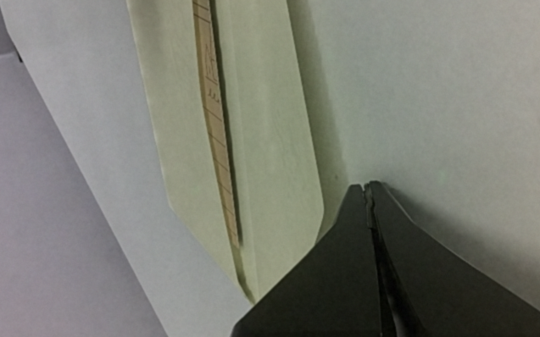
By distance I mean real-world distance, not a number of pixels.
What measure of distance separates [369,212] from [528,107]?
4.0cm

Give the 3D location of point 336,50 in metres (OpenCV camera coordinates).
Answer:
(0.018, -0.031, 0.131)

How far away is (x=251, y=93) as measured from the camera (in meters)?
0.17

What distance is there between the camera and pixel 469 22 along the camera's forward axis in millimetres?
92

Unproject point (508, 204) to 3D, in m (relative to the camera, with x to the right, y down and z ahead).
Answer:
(0.049, 0.007, 0.100)

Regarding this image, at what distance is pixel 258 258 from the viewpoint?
0.736 ft

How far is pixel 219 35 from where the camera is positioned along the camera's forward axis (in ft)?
0.61

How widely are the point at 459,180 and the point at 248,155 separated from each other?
0.324 feet

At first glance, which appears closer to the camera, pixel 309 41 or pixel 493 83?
pixel 493 83

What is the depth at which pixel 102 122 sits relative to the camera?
428mm

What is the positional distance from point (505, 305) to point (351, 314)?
2.2cm

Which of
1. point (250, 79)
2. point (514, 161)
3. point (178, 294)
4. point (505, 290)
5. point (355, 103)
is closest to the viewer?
point (505, 290)

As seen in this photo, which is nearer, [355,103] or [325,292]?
[325,292]

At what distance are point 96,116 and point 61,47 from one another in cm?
7.7

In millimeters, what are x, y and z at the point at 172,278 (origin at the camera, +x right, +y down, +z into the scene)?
(-74, 85, 412)

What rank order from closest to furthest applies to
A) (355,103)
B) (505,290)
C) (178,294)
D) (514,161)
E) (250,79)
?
(505,290) < (514,161) < (355,103) < (250,79) < (178,294)

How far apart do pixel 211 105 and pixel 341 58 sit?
8.7 centimetres

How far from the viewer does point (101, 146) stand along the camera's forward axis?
472mm

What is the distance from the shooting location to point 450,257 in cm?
8.6

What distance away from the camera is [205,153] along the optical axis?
227mm

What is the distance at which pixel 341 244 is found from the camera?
0.10m

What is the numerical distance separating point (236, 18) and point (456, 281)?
11.6cm

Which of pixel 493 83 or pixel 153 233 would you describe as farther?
pixel 153 233
